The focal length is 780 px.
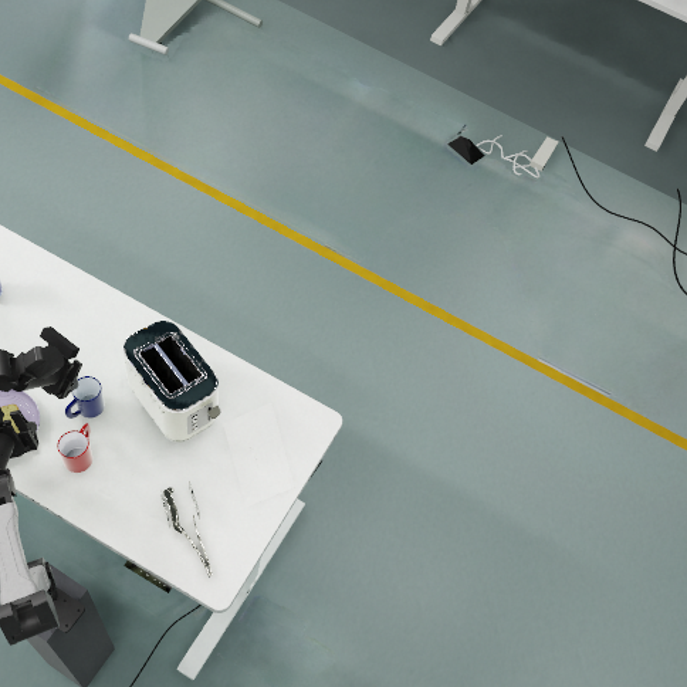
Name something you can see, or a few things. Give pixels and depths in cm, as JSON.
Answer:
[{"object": "toaster", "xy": [154, 381], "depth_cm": 184.0}, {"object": "blue mug", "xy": [94, 405], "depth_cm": 191.6}, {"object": "red mug", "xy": [75, 447], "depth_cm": 190.8}, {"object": "silver metal utensil", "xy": [169, 490], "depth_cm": 188.2}]

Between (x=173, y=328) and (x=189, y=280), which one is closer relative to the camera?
(x=173, y=328)

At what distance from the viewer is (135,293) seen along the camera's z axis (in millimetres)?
3139

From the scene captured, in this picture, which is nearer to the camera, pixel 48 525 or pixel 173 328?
pixel 173 328

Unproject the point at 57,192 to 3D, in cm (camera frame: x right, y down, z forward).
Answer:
(-123.9, -65.5, 335.8)

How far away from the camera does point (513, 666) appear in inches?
101.29

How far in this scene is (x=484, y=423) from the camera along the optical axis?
10.030 ft

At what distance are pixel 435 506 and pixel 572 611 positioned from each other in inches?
23.21

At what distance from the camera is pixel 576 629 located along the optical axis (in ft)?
8.765

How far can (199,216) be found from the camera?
11.169ft

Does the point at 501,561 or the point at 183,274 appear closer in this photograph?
the point at 501,561

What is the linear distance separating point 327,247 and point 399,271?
336 mm

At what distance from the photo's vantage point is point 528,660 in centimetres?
259.0

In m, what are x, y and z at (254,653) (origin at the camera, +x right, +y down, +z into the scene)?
(-0.283, 0.990, 2.473)

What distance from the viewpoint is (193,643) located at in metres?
2.433

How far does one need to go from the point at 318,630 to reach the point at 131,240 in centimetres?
176.3

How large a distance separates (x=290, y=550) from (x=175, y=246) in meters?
1.393

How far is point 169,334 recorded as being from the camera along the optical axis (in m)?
1.914
